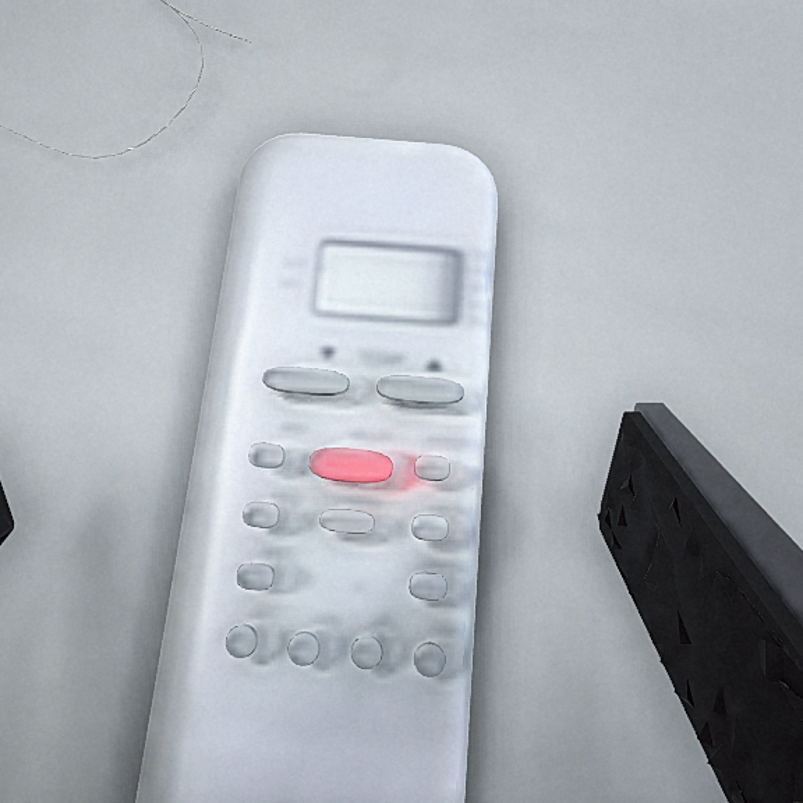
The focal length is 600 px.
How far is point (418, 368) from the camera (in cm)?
10.8
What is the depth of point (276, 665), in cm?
9.7
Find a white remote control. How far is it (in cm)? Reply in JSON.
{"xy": [280, 657], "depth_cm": 9.7}
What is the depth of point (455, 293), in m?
0.11
